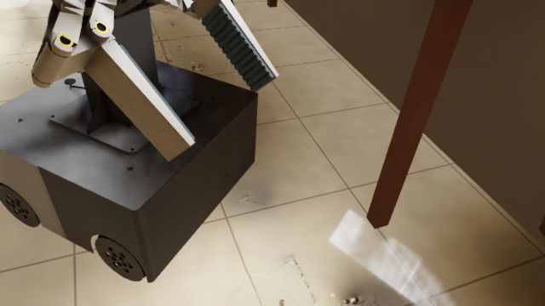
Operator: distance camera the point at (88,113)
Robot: 975 mm
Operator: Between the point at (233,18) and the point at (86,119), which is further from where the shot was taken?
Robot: the point at (86,119)
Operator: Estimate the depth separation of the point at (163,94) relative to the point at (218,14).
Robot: 813 mm
